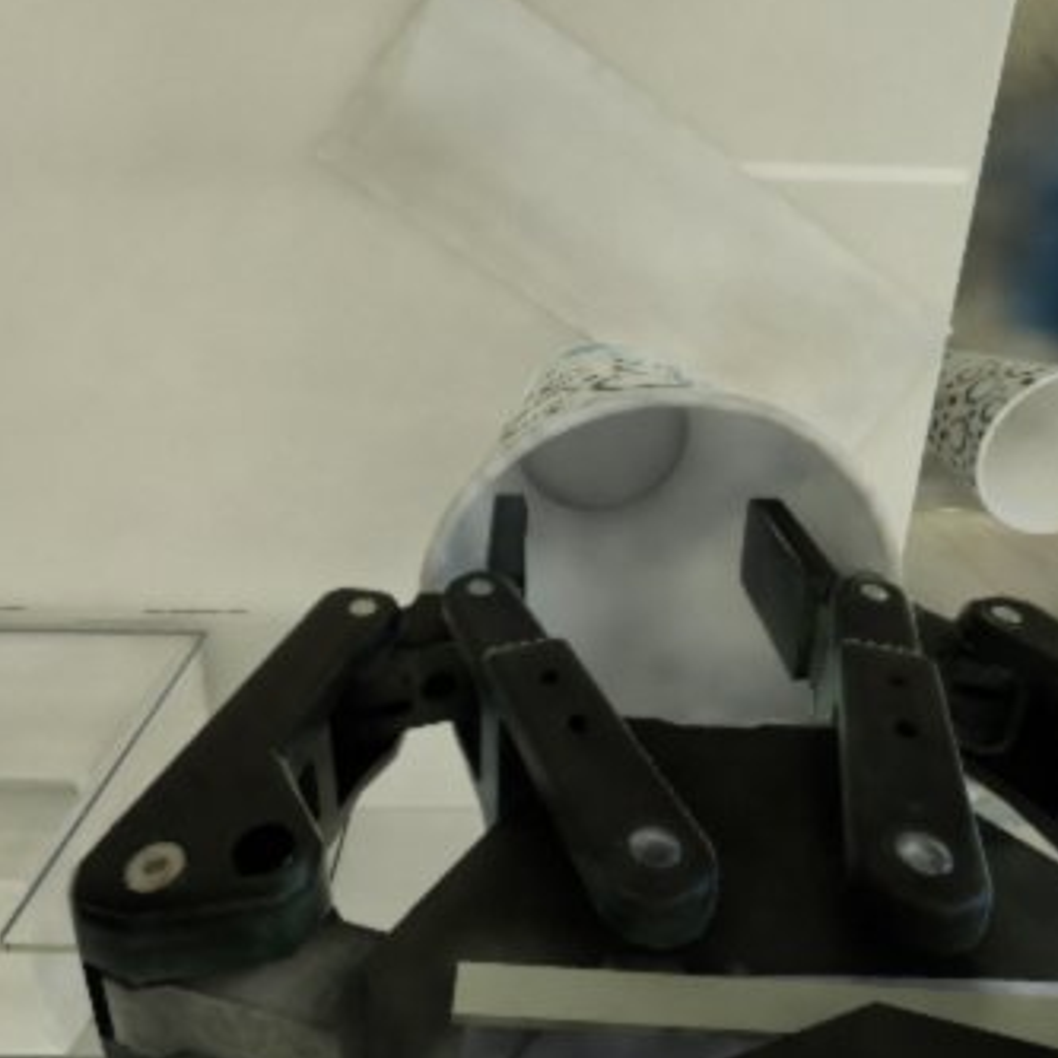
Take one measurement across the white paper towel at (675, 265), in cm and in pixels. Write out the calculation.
Physical span ≈ 23.4 cm
Endpoints: (387, 56), (881, 415)
Span in the image = √((881 − 387)² + (415 − 56)²) = 611 px
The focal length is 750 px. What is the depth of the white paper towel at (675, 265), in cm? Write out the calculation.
Distance from the camera = focal length × physical span ÷ span in the image = 750 × 23.4 ÷ 611 = 28.7 cm
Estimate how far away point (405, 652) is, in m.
0.12
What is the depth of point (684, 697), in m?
0.17
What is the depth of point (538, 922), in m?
0.07
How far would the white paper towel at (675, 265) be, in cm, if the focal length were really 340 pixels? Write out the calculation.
Distance from the camera = focal length × physical span ÷ span in the image = 340 × 23.4 ÷ 611 = 13.0 cm
